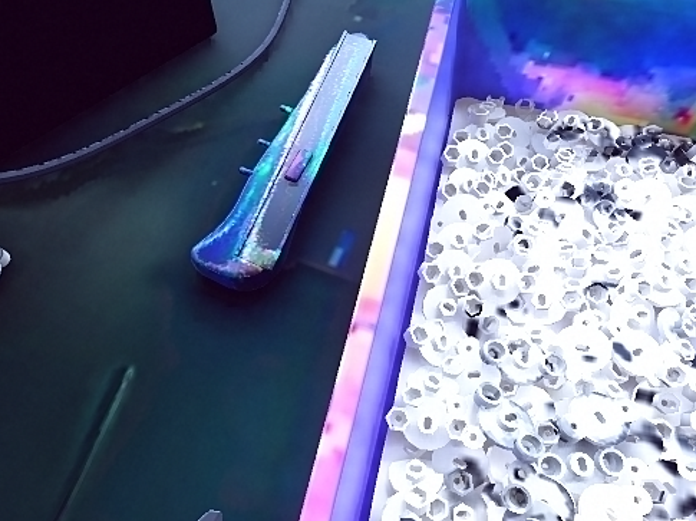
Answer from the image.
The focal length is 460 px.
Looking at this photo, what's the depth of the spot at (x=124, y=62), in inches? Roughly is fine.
Approximately 10 in
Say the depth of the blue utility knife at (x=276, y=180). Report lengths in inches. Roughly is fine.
Approximately 9 in
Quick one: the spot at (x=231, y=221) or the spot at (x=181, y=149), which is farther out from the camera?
The spot at (x=181, y=149)
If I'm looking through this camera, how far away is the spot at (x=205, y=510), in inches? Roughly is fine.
Approximately 6 in
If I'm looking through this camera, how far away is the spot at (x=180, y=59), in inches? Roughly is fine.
Approximately 11 in
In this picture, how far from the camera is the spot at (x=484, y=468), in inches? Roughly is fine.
Approximately 6 in
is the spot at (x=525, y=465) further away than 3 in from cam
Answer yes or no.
Yes
